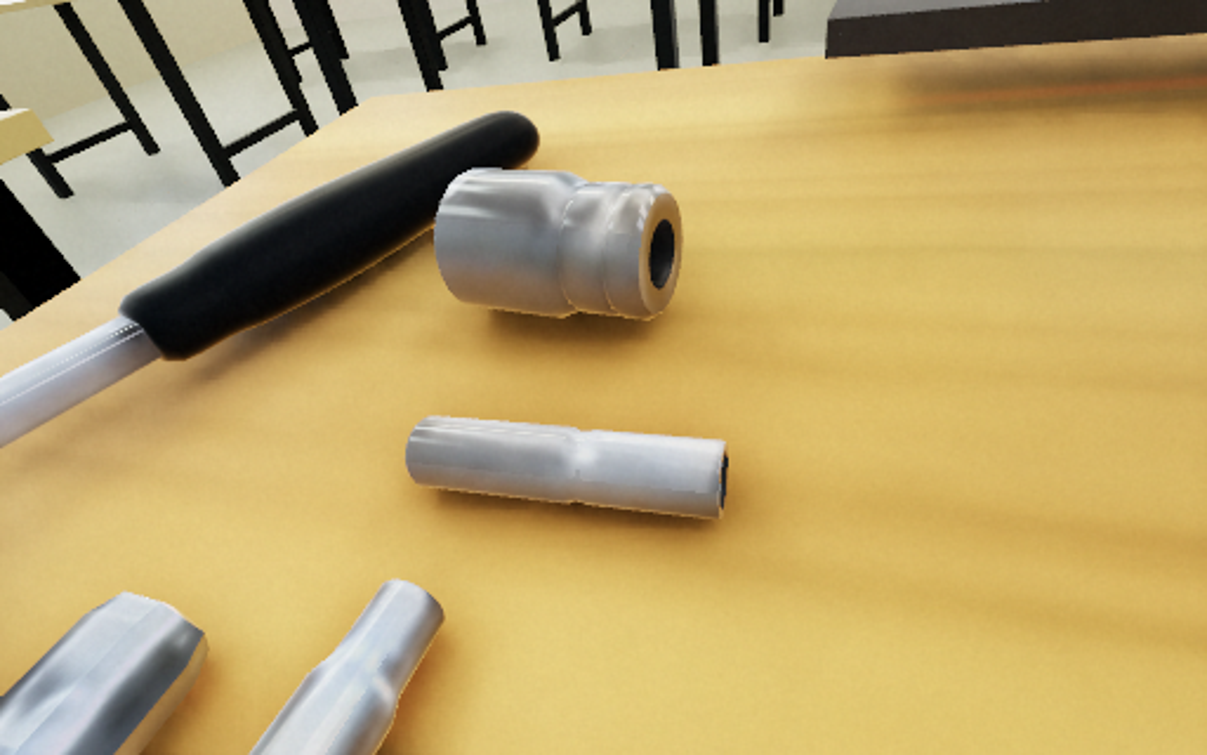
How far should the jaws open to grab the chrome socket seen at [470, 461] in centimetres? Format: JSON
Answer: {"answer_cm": 1.1}
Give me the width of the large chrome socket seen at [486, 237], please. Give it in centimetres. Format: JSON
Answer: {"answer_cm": 2.9}
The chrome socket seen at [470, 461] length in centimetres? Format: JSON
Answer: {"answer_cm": 5.1}
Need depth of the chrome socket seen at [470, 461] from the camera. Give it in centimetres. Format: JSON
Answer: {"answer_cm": 9.9}
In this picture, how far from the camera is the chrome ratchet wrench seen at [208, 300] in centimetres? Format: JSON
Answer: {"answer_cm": 14.0}
